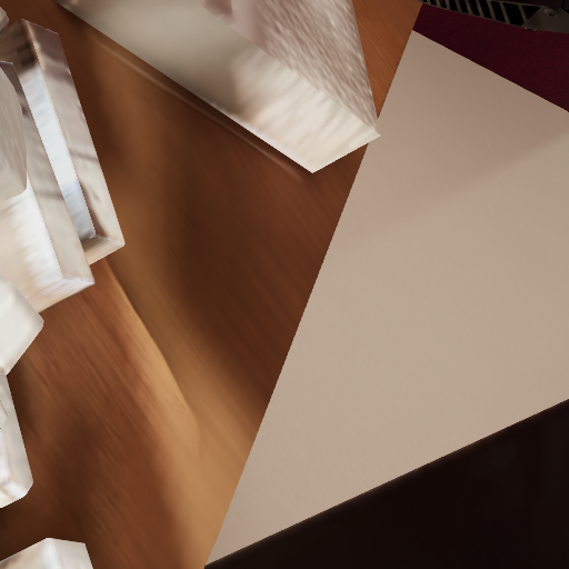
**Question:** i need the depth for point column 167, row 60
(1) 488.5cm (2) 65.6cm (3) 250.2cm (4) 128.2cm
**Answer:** 2

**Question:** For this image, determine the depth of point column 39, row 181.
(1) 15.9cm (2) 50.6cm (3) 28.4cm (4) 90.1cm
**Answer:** 2

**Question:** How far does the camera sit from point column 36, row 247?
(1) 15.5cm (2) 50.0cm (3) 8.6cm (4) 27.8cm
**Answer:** 2

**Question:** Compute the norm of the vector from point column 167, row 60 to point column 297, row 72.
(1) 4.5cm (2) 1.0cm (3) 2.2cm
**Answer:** 1

